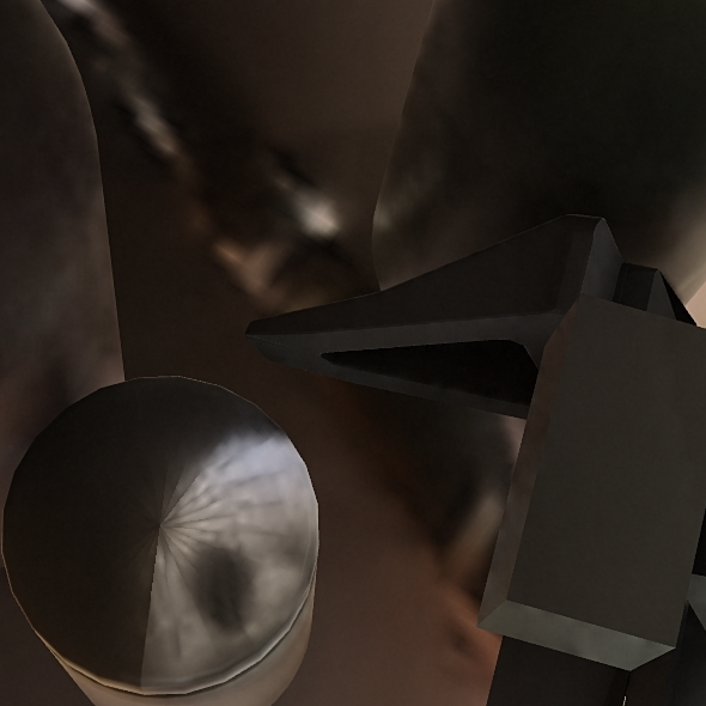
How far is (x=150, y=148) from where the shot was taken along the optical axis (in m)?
0.490

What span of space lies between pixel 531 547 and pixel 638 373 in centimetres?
2.7

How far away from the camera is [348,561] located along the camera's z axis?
463 millimetres

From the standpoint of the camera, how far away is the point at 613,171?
333 mm

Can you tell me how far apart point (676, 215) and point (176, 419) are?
10.1 cm

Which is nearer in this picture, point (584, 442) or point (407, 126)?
point (584, 442)

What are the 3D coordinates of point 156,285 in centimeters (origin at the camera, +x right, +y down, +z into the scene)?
(-4.9, -1.7, 47.9)

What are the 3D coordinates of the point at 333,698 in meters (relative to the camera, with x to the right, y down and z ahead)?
(-0.005, 0.082, 0.454)

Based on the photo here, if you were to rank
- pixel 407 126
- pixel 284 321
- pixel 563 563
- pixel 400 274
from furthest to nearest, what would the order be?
pixel 400 274 → pixel 407 126 → pixel 284 321 → pixel 563 563

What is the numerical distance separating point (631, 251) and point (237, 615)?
0.335ft

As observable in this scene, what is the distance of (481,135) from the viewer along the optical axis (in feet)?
1.159

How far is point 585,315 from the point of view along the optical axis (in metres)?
0.250

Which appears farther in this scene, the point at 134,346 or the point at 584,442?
the point at 134,346

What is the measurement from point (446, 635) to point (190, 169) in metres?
0.135

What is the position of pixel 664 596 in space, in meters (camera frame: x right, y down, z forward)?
(0.039, 0.031, 0.241)

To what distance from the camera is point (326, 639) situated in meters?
0.457

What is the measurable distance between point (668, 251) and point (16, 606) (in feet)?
0.598

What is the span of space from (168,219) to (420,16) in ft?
0.289

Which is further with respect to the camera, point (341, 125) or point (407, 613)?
point (341, 125)

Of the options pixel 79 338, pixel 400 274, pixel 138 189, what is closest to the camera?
pixel 79 338

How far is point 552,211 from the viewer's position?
0.358 meters

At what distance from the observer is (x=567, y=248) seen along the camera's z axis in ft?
1.086

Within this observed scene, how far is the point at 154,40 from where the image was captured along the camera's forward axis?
1.636 feet
